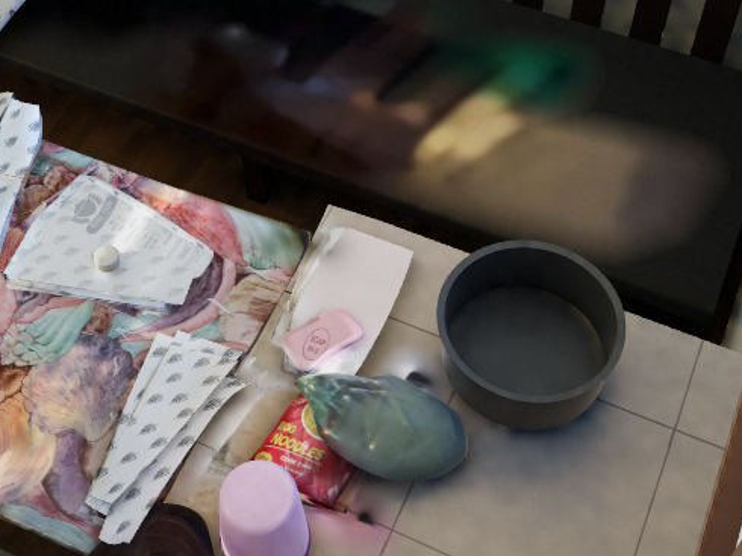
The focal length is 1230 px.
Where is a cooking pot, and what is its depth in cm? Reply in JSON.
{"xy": [544, 311], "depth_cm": 184.2}
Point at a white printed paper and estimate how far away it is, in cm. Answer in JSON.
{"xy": [187, 368], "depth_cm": 179.3}
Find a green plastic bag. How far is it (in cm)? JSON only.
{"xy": [376, 441], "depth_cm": 165.4}
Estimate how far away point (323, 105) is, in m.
2.647
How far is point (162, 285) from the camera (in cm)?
190.1
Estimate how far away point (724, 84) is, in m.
2.633
